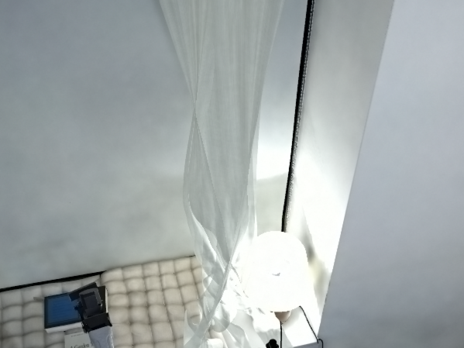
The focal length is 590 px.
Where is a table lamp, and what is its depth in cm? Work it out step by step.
Location: (259, 285)
Opposite edges: (256, 306), (299, 241)
Size in the image = sqrt((299 - 256)**2 + (306 - 241)**2) = 78 px
True size ~ 27.7 cm
Depth = focal length * true size / size in the image = 590 * 27.7 / 78 = 209.5 cm
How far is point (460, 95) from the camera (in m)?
1.485
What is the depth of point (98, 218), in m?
2.090
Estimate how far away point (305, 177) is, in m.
2.041
